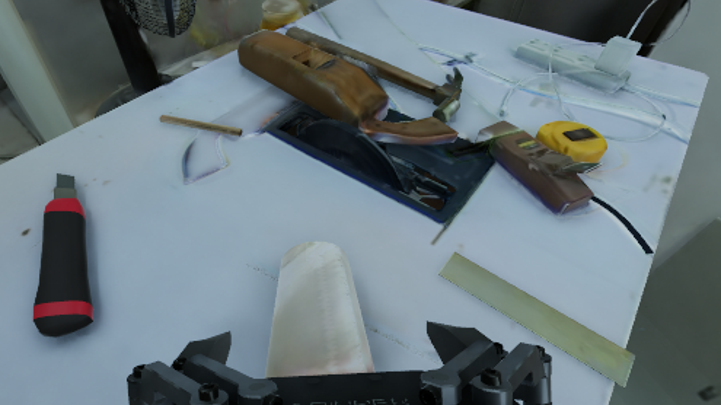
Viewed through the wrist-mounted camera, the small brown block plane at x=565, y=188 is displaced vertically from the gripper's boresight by seventy-eight millimetres up.
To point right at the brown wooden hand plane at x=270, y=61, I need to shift fifty-six millimetres to the left and two hundred fifty-two millimetres up.
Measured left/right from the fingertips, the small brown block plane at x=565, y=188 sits two hundred fifty-one millimetres to the right.
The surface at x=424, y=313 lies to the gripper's right.
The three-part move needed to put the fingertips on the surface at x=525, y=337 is one hundred sixty-four millimetres to the right, forty-two millimetres down and ninety-two millimetres forward.
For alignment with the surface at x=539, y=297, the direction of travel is right.
